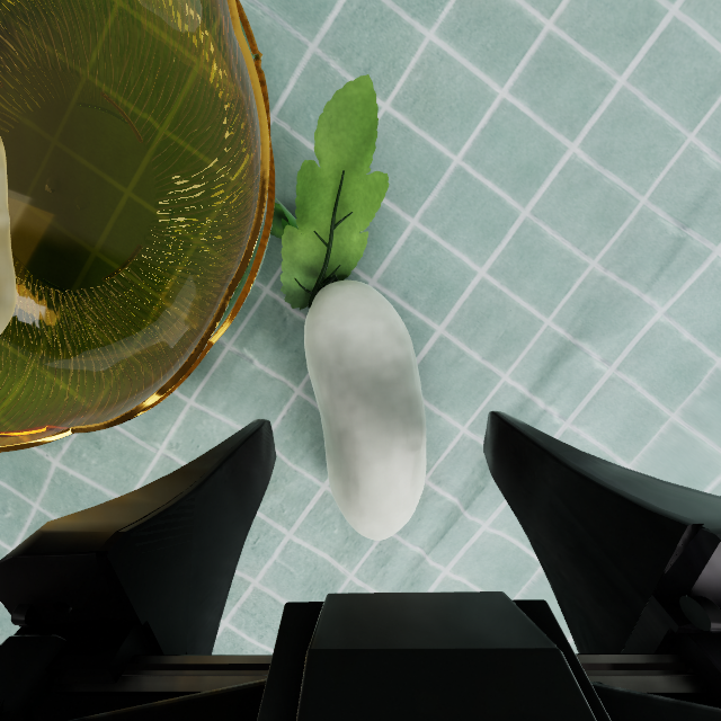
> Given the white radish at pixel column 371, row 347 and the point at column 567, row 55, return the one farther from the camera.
My answer is the point at column 567, row 55.
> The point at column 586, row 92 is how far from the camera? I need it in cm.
I'd estimate 13.8 cm.
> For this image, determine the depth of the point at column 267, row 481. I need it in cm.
It's 10.9 cm away.
